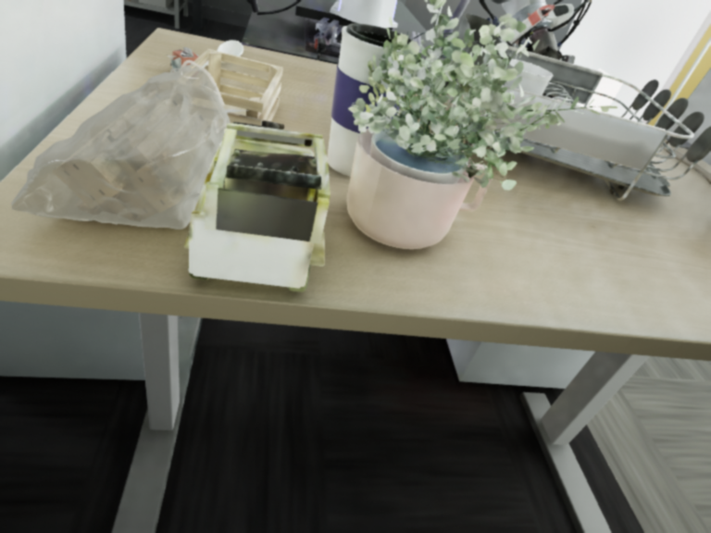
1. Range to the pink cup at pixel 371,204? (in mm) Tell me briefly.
Depth: 457 mm.
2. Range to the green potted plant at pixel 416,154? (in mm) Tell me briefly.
Depth: 472 mm.
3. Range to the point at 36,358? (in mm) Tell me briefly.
Depth: 1036 mm.
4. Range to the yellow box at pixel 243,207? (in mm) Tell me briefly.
Depth: 325 mm.
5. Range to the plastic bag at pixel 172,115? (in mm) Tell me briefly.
Depth: 407 mm.
